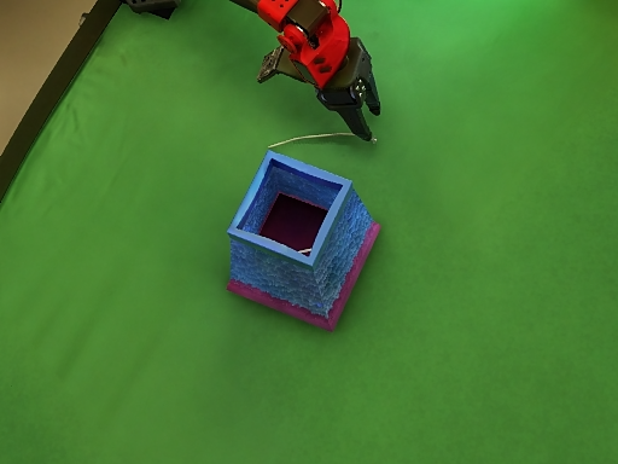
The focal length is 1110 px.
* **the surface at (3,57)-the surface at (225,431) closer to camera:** The surface at (225,431).
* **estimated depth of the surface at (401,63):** 1.3 m.
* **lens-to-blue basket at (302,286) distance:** 1.1 m.
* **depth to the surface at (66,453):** 1.2 m.
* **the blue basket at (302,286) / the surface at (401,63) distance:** 0.3 m.
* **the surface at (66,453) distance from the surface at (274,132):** 0.4 m.
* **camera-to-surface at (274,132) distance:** 1.2 m.
